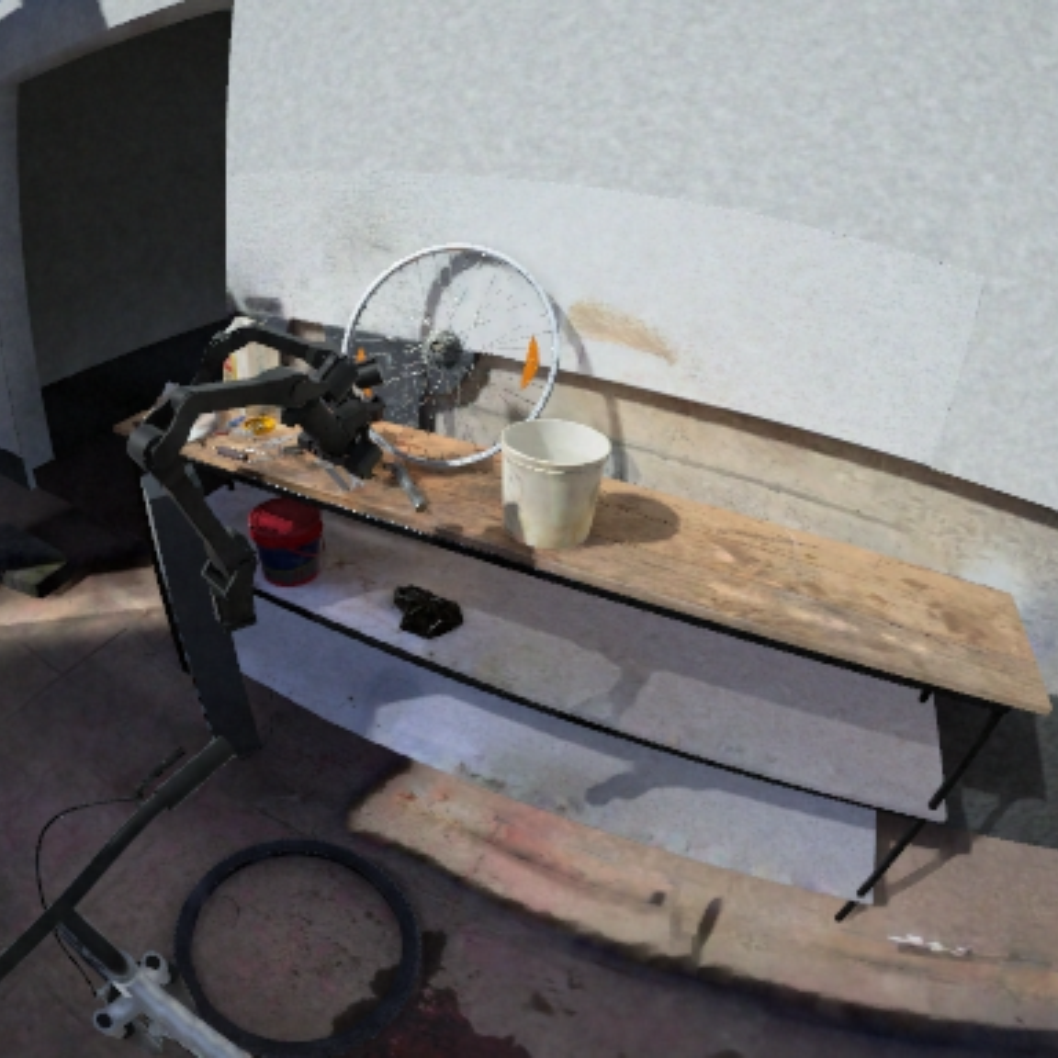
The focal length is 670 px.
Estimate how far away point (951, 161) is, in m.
1.085
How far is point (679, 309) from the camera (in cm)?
148.3
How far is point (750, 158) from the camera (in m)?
1.260
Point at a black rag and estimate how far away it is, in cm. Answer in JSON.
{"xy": [447, 615], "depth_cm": 172.9}
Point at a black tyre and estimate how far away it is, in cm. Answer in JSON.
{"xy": [260, 852], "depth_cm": 158.0}
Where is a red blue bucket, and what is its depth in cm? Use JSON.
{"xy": [298, 557], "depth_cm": 174.9}
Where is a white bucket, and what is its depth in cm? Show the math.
Position in the image: (552, 513)
Edges: (504, 483), (600, 483)
Size in pixels = 600 - 504 = 96 px
True size ≈ 19.2 cm
Distance from the camera = focal length × true size / size in pixels = 670 × 19.2 / 96 = 134.0 cm
